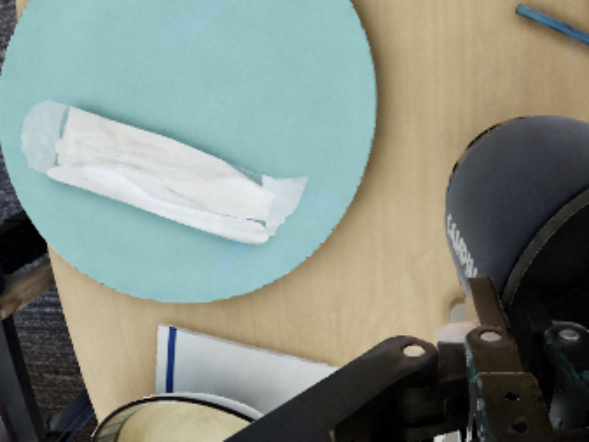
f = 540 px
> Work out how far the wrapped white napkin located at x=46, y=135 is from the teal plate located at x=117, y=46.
8.3 cm
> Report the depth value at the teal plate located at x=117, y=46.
34.5 cm
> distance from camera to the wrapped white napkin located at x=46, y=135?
36.4 cm
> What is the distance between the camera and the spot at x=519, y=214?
15.0 cm
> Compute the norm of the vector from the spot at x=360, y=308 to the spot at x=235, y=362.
10.6 cm
